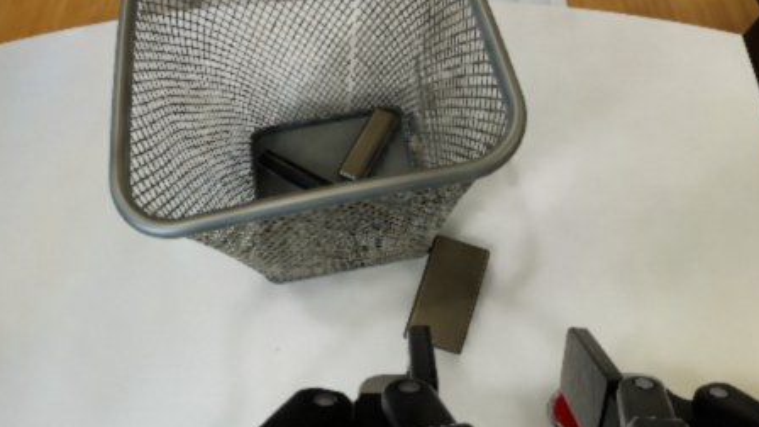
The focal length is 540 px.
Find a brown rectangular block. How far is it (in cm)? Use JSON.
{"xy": [448, 310], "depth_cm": 21.3}
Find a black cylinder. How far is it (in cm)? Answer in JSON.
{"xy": [273, 165], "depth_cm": 22.1}
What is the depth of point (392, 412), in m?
0.11
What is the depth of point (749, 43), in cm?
49.1
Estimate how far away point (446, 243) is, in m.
0.22
